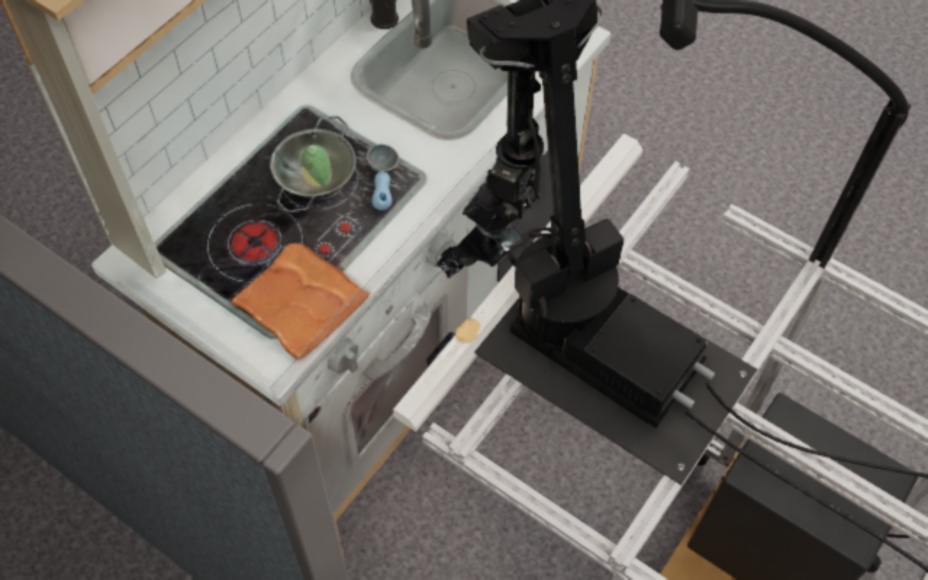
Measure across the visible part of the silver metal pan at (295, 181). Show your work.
Real span ~ 9.9 cm
Opposite edges: (278, 185), (347, 140)
Apparent span = sqrt((347 - 278)**2 + (185 - 140)**2) = 82 px
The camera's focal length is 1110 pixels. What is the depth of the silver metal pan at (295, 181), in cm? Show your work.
Distance from the camera = focal length * real span / apparent span = 1110 * 9.9 / 82 = 134.0 cm
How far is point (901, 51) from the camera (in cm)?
231.1
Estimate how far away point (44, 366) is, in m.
1.168
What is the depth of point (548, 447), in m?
1.827
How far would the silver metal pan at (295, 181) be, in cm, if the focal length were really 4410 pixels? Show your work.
Distance from the camera = focal length * real span / apparent span = 4410 * 9.9 / 82 = 532.4 cm
